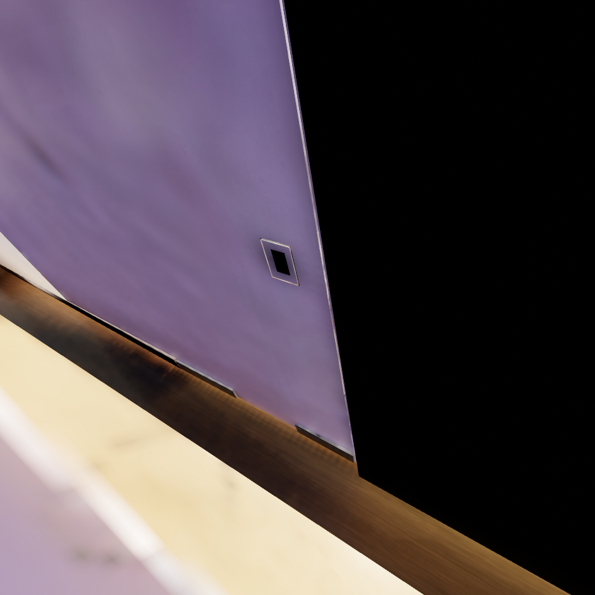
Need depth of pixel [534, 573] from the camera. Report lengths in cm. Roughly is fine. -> 134 centimeters, roughly.
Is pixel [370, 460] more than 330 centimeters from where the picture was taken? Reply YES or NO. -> NO.
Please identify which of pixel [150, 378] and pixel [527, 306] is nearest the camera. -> Pixel [527, 306] is in front.
